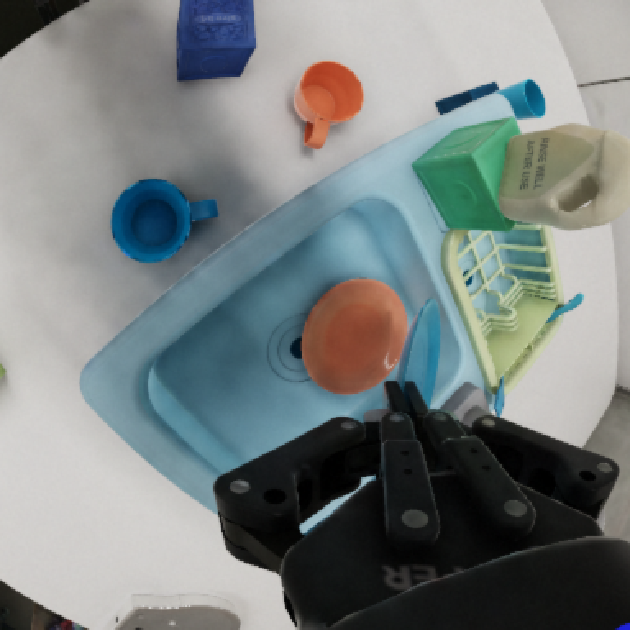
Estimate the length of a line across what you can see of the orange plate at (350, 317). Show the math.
Physical size ≈ 9.8 cm
Edge pixels: (312, 378), (396, 294)
Size in the image = √((396 − 312)² + (378 − 294)²) = 119 px
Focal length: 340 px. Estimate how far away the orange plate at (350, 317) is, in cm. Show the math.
Depth = focal length × physical size ÷ size in the image = 340 × 9.8 ÷ 119 = 28.0 cm
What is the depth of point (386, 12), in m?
0.268
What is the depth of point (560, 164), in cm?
13.8
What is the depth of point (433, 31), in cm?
29.8
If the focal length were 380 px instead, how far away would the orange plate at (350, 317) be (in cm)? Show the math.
Depth = focal length × physical size ÷ size in the image = 380 × 9.8 ÷ 119 = 31.3 cm
